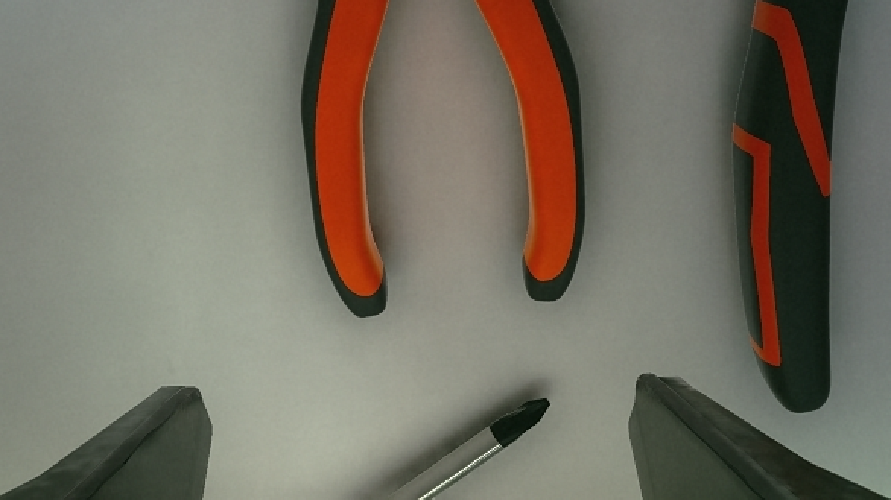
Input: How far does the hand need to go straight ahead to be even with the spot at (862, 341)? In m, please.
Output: Looks like 0.055 meters.
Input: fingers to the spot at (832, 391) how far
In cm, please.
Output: My estimate: 13.4 centimeters.
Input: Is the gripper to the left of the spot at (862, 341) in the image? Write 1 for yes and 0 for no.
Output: 1
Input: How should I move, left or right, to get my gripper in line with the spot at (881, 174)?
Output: Should be right.
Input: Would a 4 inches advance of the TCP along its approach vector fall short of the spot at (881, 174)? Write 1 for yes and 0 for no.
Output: 0
